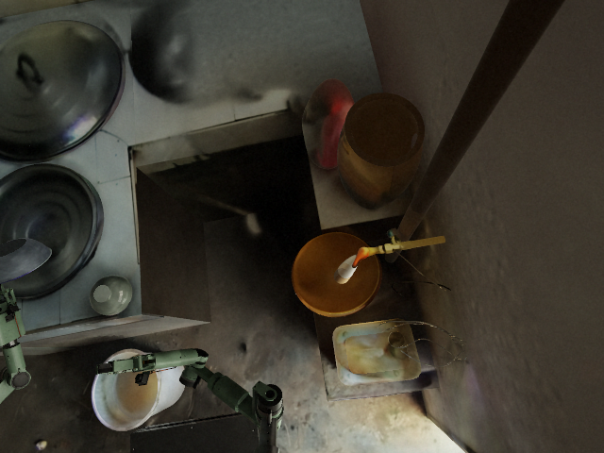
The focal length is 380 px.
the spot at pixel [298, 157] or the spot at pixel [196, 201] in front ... The spot at pixel [298, 157]
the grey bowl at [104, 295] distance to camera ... 1.29 meters
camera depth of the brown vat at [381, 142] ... 1.33 meters
